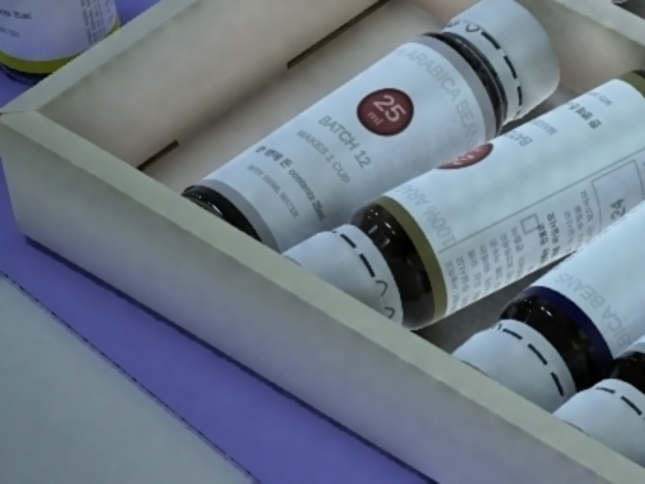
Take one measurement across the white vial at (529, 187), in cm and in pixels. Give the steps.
Physical size: about 2.4 cm
Endpoints: (502, 133), (564, 255)
Size in pixels = sqrt((564 - 502)^2 + (255 - 133)^2) = 137 px
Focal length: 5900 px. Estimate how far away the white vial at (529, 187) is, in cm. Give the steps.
Depth = focal length * physical size / size in pixels = 5900 * 2.4 / 137 = 103.4 cm
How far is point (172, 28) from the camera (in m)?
1.078
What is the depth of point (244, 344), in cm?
103.2
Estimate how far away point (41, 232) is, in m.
1.066
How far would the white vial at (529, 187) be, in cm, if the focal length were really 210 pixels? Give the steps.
Depth = focal length * physical size / size in pixels = 210 * 2.4 / 137 = 3.7 cm
